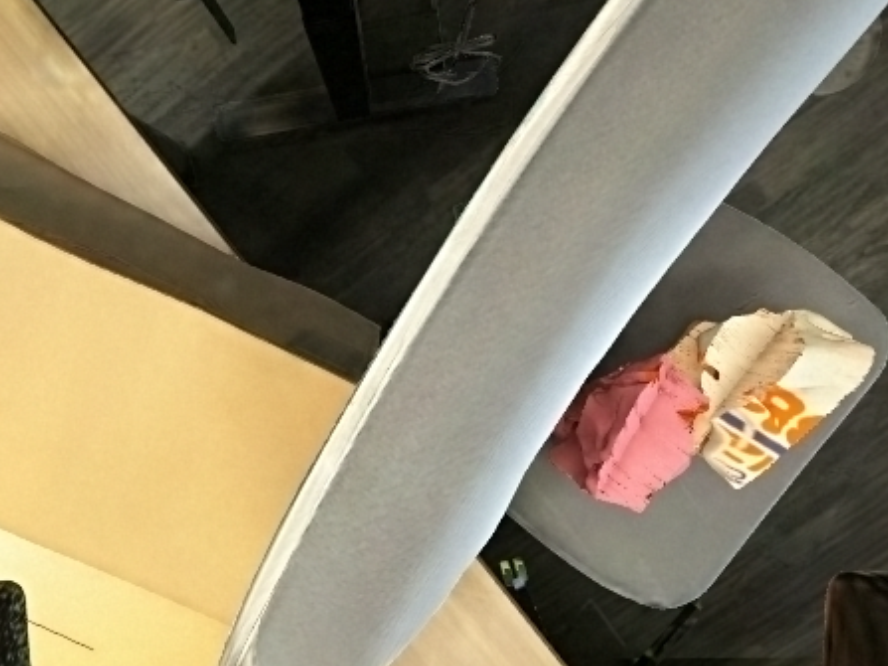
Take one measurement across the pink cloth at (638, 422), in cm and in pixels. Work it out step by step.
Physical size ≈ 17.5 cm
Edge pixels: (578, 482), (685, 376)
Size in pixels = √((685 − 578)² + (482 − 376)²) = 151 px
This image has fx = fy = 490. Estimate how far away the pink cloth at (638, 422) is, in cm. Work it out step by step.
Depth = focal length × physical size / size in pixels = 490 × 17.5 / 151 = 56.8 cm
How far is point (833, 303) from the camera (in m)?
0.62
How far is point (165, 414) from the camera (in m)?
0.25
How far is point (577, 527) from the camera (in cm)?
67.5
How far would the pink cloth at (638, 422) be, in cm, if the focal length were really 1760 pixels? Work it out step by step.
Depth = focal length × physical size / size in pixels = 1760 × 17.5 / 151 = 204.0 cm
